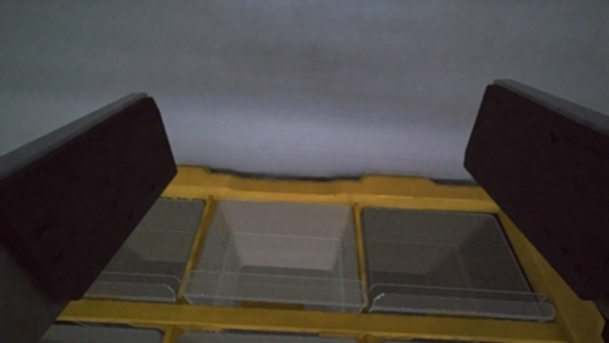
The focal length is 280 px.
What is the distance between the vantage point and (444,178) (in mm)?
241

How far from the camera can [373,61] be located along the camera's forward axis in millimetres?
162

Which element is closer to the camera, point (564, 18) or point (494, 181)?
point (494, 181)

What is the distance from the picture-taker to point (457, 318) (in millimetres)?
173

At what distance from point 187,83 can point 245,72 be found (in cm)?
3.9

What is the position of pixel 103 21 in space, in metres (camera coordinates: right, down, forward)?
(-0.109, -0.081, 0.150)

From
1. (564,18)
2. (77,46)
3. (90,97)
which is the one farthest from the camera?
(90,97)

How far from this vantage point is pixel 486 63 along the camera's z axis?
16.0 cm

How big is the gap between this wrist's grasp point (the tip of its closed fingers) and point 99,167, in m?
0.050

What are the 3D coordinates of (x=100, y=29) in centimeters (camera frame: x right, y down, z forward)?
(-11.2, -7.8, 15.3)

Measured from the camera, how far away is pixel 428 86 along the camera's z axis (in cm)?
17.3

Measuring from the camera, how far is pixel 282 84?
176mm

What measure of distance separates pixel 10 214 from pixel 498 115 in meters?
0.092

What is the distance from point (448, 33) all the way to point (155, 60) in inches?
6.58

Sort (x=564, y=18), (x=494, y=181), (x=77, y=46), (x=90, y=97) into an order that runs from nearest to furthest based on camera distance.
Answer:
1. (x=494, y=181)
2. (x=564, y=18)
3. (x=77, y=46)
4. (x=90, y=97)

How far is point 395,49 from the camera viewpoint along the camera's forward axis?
0.156m

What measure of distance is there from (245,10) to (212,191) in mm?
137

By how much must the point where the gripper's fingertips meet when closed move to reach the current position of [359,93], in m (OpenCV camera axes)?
(0.032, -0.039, 0.101)

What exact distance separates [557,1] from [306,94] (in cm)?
13.3

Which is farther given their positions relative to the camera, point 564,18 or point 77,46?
point 77,46

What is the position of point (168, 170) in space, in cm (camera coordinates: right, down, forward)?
(-3.9, 0.0, 8.0)

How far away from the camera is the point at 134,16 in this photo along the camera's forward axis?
148 mm

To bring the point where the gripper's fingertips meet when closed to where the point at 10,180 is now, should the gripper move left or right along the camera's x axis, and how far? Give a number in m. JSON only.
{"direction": "left", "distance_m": 0.045}

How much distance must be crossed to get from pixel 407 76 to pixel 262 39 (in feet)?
0.290

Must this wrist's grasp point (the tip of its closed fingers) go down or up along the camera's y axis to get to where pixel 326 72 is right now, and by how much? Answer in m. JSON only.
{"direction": "up", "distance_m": 0.049}

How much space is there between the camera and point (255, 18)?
0.146 meters
